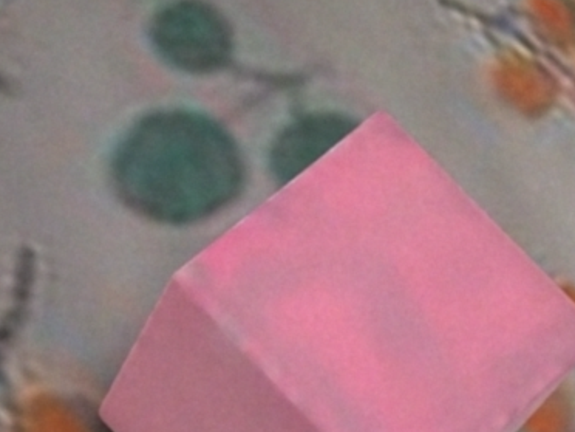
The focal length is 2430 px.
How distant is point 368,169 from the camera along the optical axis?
1.746 ft

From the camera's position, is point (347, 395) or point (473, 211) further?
point (473, 211)

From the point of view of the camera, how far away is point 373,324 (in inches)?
20.18

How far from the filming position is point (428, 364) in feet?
1.679

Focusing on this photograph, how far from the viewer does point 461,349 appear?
51.6 centimetres

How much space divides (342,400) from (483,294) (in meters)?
0.044

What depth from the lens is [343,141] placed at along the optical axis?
1.754 feet

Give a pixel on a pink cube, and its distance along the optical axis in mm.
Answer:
[382,271], 520 mm

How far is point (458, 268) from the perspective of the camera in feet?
1.727

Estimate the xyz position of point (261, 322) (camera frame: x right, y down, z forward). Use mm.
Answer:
(-5, 22, 504)

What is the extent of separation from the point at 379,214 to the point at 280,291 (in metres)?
0.032

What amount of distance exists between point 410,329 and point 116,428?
0.264 feet

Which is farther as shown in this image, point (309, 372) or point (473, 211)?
point (473, 211)

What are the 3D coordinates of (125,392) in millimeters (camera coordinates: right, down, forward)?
(-36, 39, 543)

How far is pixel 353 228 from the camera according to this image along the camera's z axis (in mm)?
523

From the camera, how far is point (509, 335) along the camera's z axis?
522mm
